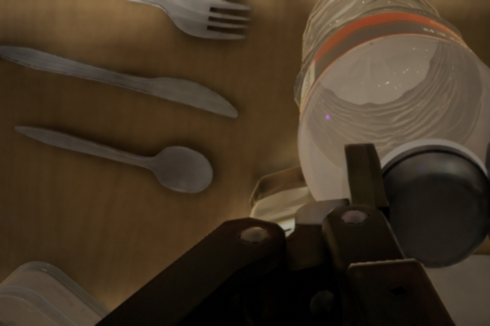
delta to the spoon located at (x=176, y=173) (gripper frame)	12 centimetres to the left, 12 centimetres down, 27 centimetres forward
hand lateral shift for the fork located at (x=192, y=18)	10 centimetres to the left
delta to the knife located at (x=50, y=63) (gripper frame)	20 centimetres to the left, 4 centimetres down, 27 centimetres forward
